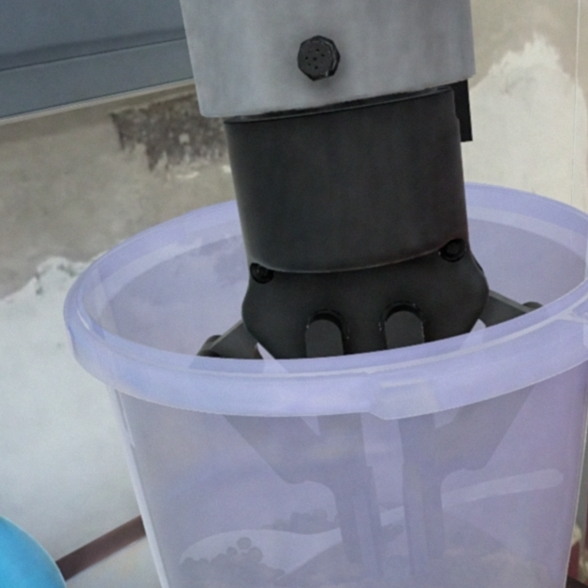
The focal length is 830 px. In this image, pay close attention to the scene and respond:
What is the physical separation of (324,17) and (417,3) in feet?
0.086

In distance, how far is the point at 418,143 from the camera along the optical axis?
0.241 meters

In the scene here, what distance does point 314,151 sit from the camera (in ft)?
0.778

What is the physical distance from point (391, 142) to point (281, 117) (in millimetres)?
32

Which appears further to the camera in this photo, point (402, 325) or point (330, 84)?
point (402, 325)

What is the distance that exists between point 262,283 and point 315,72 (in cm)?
8.4

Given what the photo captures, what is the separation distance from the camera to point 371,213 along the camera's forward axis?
9.48 inches

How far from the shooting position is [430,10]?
22.8cm

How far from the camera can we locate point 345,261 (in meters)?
0.245

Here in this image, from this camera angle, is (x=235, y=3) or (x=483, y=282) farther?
(x=483, y=282)

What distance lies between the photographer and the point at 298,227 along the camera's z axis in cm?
24.6

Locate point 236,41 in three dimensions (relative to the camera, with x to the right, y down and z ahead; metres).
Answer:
(-0.016, -0.069, 0.231)

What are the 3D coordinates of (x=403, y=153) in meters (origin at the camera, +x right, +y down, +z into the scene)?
(0.031, -0.040, 0.239)

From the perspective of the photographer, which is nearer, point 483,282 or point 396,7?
point 396,7

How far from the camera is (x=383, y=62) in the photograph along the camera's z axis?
225 millimetres

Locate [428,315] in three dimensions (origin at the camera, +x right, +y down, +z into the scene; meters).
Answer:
(0.045, 0.007, 0.273)

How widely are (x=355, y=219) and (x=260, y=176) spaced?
32 millimetres

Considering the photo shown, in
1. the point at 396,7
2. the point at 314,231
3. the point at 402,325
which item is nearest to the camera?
the point at 396,7

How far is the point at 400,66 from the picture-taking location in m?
0.227

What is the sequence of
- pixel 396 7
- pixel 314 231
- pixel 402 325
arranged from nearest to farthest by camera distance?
pixel 396 7 → pixel 314 231 → pixel 402 325

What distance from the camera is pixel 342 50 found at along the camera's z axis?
0.730ft

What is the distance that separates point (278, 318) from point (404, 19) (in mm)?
105

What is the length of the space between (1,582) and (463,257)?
7.56 inches
